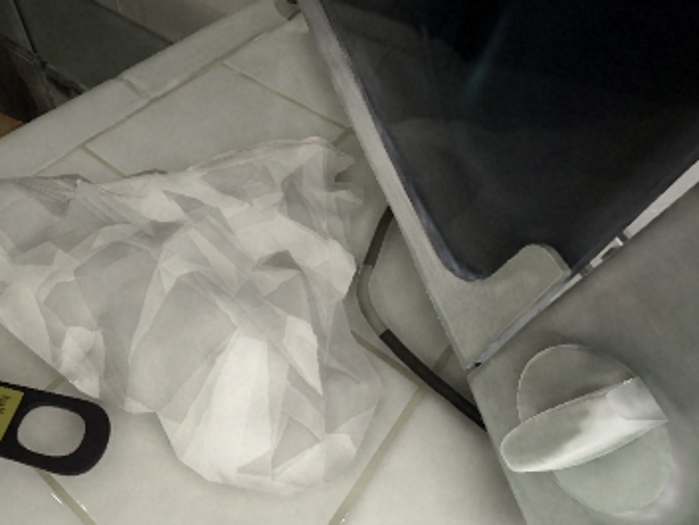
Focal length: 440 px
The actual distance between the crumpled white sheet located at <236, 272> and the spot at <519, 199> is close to 9.8 centimetres.
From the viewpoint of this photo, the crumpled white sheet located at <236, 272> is 16.8 centimetres away.
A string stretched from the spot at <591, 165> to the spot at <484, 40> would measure 5.1 centimetres.
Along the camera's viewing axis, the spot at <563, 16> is 11.5 centimetres out.
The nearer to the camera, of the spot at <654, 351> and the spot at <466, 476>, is the spot at <654, 351>.
